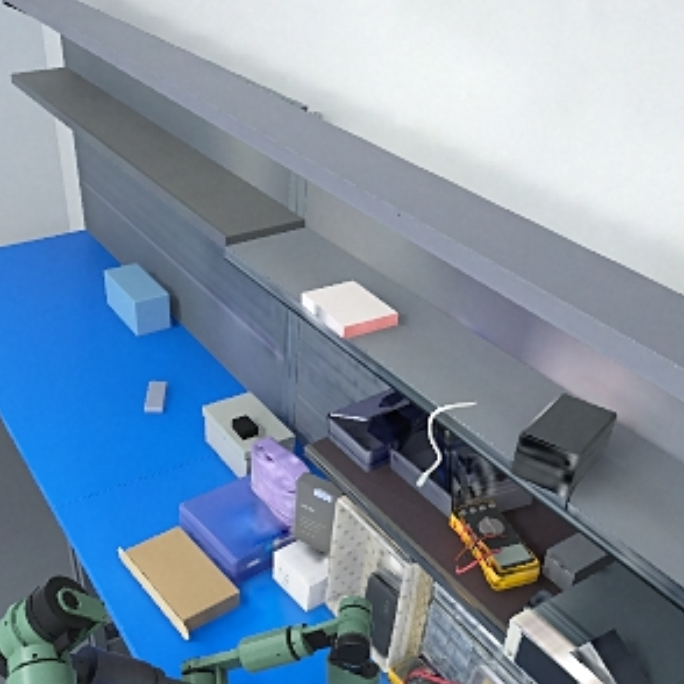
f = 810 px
Along the viewing direction, how far away is pixel x=601, y=410? Use m. Tell me briefly.
Answer:
In camera coordinates, pixel x=601, y=410 has a depth of 1.34 metres.
Camera-to-brown cardboard box at pixel x=184, y=601 range? Use m. Answer in a sentence.
Answer:
From the viewpoint of this photo, the brown cardboard box at pixel x=184, y=601 is 1.81 metres away.
From this vantage point, how far off is pixel x=399, y=664? Use m. Tell me briefly.
Answer:
The range from the camera to pixel x=399, y=664 is 1.72 metres.
Looking at this photo, what's the depth of pixel x=503, y=557? Use m. Answer in a sentence.
Answer:
From the look of it, pixel x=503, y=557 is 1.39 metres from the camera.
Estimate the true distance between pixel x=594, y=422 and pixel x=399, y=664. Use m. Tell me briefly.
Answer:
The Euclidean distance from pixel x=594, y=422 to pixel x=399, y=664 measures 0.76 metres.
